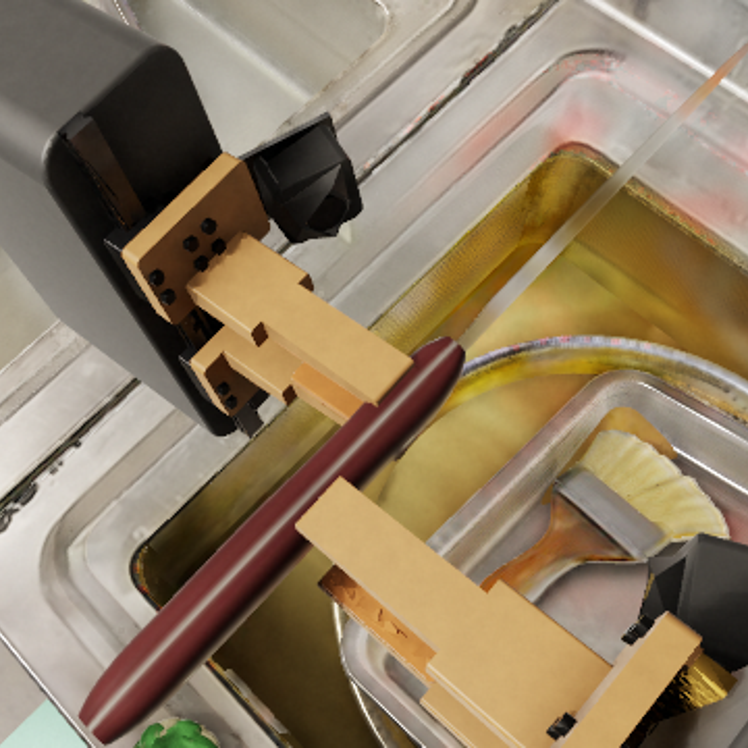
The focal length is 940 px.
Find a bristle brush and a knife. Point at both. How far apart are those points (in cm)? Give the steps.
Bristle brush: pixel (643, 489), depth ≈ 62.8 cm
Knife: pixel (192, 609), depth ≈ 19.8 cm
Difference across the image ≈ 28.1 cm
Depth difference = 62.8 − 19.8 = 43.0 cm
Distance = √(difference across the image² + depth difference²) = √(28.1² + 43.0²) = 51.4 cm
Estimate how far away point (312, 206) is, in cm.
25.9
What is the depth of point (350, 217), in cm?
27.4
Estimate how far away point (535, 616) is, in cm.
16.7
